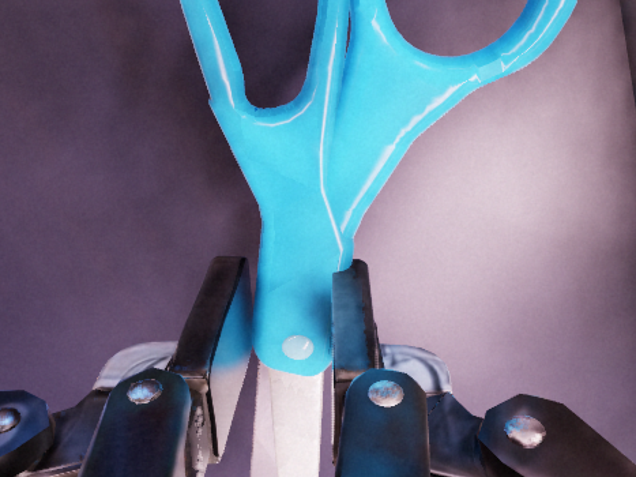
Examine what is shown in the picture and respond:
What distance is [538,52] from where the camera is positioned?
0.10m

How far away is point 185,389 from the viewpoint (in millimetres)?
88

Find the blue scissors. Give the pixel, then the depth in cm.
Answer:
(319, 136), 10.6 cm

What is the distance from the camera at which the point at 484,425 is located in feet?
0.26

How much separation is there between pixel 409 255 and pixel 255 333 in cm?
5.8

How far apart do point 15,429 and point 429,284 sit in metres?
0.12

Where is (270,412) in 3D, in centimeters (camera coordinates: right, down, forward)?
(-1.1, 4.1, 14.1)

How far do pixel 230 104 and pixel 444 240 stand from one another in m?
0.08

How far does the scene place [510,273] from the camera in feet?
0.56

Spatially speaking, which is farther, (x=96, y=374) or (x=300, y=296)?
(x=96, y=374)

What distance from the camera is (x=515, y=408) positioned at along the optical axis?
8.2 cm

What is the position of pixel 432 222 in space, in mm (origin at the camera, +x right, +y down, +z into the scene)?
(31, -4, 163)

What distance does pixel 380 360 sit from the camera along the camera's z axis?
99 mm

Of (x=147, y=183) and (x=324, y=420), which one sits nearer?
(x=147, y=183)

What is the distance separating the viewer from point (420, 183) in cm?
15.7

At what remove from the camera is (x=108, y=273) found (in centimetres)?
17.2

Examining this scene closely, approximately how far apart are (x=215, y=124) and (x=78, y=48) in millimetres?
35

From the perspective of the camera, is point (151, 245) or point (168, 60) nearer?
point (168, 60)
